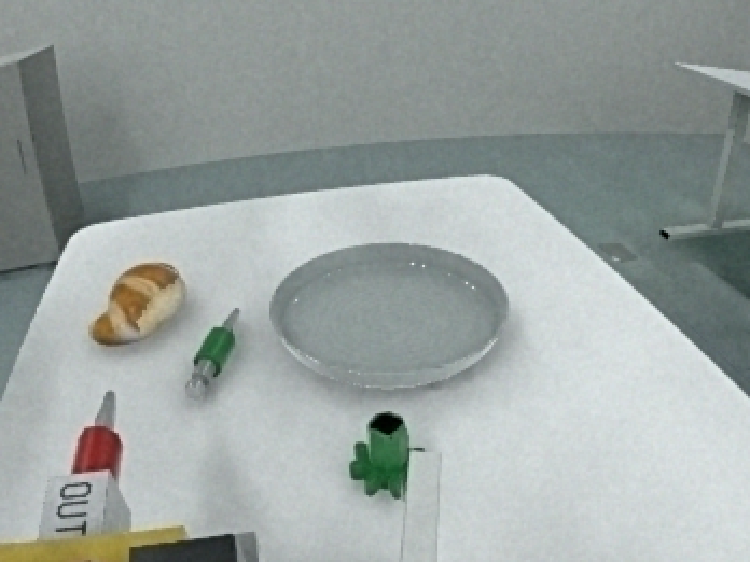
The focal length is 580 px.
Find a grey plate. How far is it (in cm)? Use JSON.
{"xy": [404, 306], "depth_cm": 47.6}
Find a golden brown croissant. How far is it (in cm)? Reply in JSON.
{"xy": [139, 298], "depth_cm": 42.7}
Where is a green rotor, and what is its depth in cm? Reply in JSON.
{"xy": [382, 453], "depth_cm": 31.7}
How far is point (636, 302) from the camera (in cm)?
51.6
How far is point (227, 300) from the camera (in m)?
0.495
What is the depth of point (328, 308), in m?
0.470
